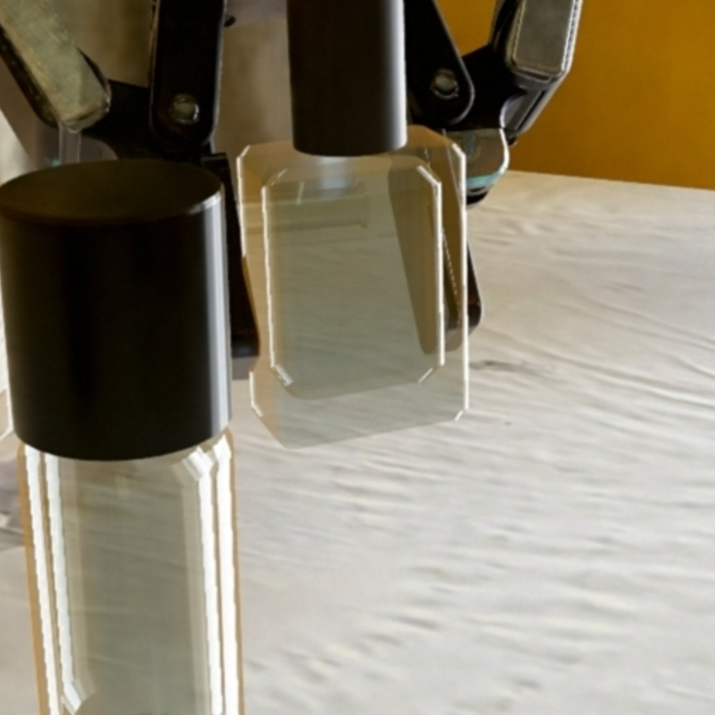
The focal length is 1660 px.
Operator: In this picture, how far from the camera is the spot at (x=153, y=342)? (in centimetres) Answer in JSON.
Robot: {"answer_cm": 22.2}
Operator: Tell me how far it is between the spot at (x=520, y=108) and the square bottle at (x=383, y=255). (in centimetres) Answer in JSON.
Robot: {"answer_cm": 5.9}
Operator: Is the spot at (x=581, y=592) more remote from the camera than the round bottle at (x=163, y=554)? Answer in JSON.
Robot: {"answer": true}
